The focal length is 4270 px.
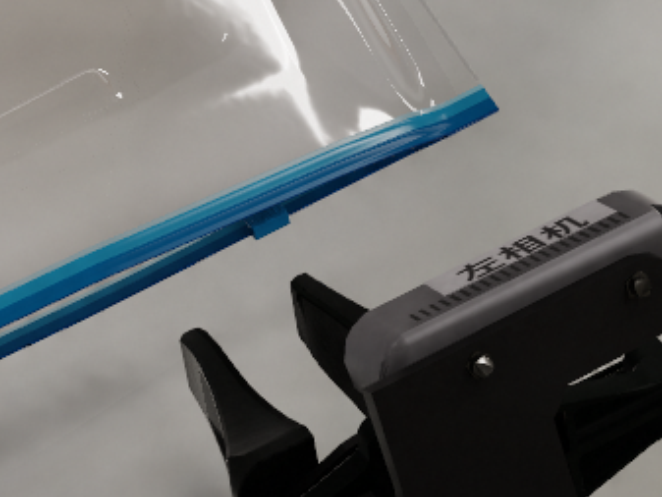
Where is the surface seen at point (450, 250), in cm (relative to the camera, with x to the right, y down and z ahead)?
(3.5, 0.1, 124.1)

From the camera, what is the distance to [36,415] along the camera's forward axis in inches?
47.57

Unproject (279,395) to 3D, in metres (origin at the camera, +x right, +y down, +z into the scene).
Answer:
(-0.015, 0.042, 1.214)

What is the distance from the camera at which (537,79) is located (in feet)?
4.181

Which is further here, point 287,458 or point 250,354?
point 250,354

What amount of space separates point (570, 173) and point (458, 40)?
5.7cm

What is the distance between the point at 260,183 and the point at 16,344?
0.081m

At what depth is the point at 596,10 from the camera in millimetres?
1288

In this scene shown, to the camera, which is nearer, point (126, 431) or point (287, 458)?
point (287, 458)

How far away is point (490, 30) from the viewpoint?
1.284 meters

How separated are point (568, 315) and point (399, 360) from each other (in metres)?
0.043

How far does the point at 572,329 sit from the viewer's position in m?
1.023

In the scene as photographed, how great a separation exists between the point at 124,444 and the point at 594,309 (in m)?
0.221

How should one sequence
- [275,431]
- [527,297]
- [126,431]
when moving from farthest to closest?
[126,431] → [275,431] → [527,297]

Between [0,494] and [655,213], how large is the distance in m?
0.247

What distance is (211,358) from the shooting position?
3.696 feet

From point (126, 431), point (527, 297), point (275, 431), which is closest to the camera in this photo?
point (527, 297)

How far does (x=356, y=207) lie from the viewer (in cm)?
124.8

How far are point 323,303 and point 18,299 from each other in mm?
85

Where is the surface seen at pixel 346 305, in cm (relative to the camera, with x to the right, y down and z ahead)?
(0.4, 1.5, 113.4)

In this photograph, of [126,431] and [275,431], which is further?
[126,431]

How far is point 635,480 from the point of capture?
120.2 cm

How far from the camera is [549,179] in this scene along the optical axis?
49.42 inches
